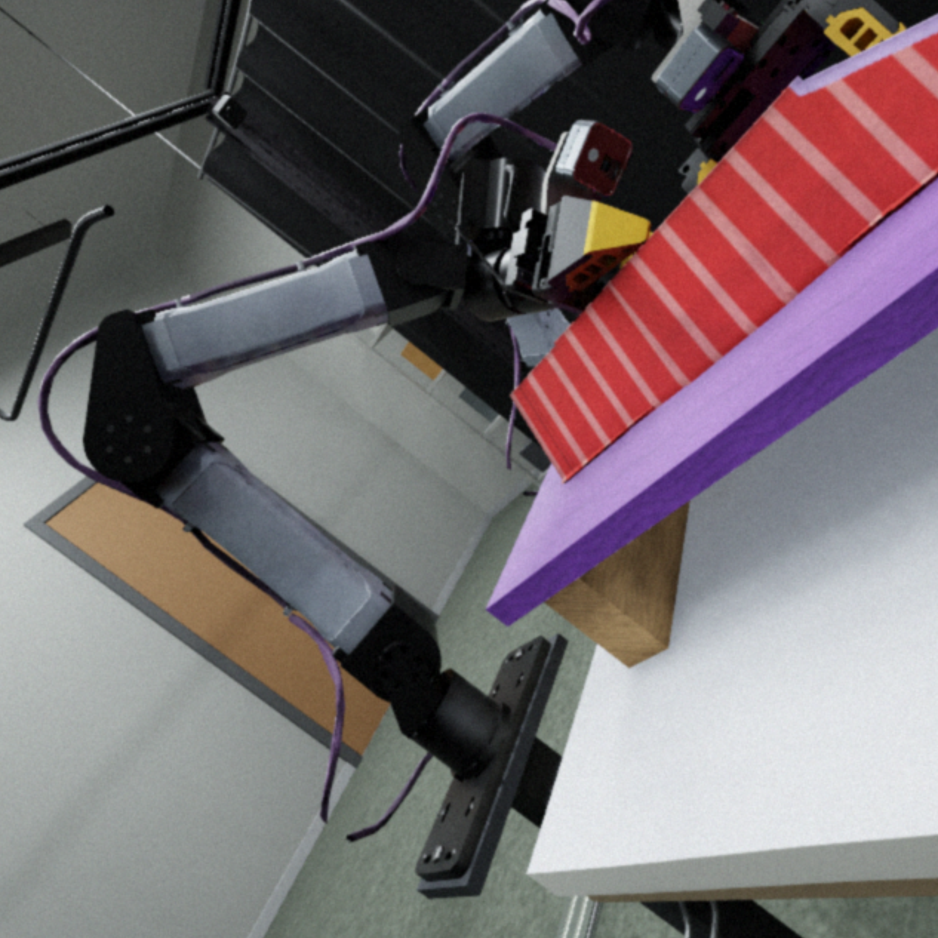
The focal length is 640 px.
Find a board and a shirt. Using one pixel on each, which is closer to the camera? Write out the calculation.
Board: at (597, 574), depth ≈ 43.2 cm
Shirt: at (888, 91), depth ≈ 29.7 cm
Comparison: 29.7 < 43.2
Closer: shirt
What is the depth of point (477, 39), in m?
1.798
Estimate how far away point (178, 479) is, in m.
0.483
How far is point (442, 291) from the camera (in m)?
0.509
